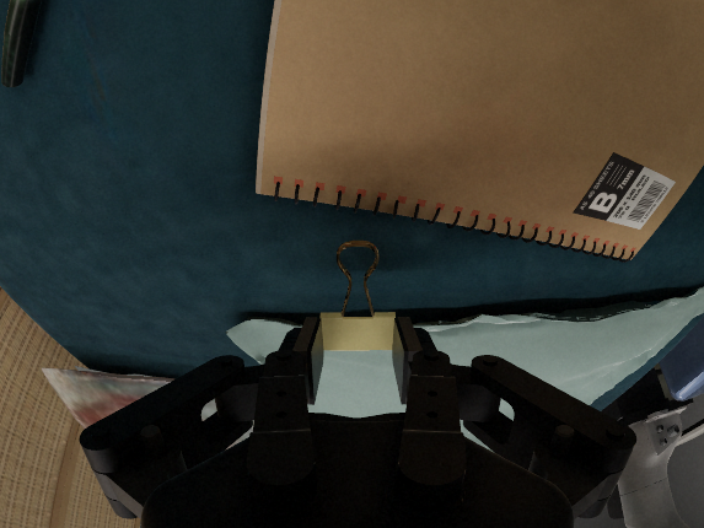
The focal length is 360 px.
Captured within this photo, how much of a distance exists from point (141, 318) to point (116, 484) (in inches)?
8.30

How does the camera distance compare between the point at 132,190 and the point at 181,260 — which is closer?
the point at 132,190

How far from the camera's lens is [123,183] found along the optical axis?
15.0cm

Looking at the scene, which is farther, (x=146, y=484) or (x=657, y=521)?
(x=657, y=521)

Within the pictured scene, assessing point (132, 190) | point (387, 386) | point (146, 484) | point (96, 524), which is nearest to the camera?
point (146, 484)

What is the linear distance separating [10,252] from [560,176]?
0.355 metres

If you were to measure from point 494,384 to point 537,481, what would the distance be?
41 millimetres

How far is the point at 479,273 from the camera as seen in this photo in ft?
0.640

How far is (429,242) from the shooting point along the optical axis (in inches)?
7.00

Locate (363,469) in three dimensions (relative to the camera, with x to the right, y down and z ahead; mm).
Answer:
(2, 41, 64)

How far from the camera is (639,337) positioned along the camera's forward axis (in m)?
0.244

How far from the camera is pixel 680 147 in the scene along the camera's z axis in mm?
114

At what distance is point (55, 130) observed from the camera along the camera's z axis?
124 mm

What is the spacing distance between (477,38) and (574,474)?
0.412 ft

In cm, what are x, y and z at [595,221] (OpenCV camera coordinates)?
(12.1, -2.1, 15.1)

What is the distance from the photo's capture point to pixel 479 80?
0.106 meters

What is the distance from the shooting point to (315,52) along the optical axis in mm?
101
